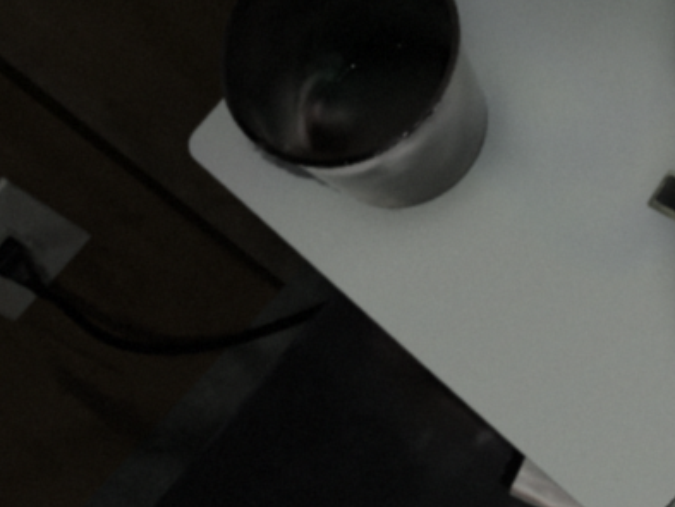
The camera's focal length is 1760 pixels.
Is the metal cup at pixel 373,16 out past 82 cm from the camera?
A. No
B. Yes
Answer: A. No
How far does the camera sit from pixel 320,200?
A. 231.5 cm
B. 115.3 cm
C. 57.5 cm
Answer: C. 57.5 cm
Estimate the camera's range to pixel 184,377.
A. 155.4 cm
B. 326.8 cm
C. 73.9 cm
D. 687.3 cm
Answer: A. 155.4 cm
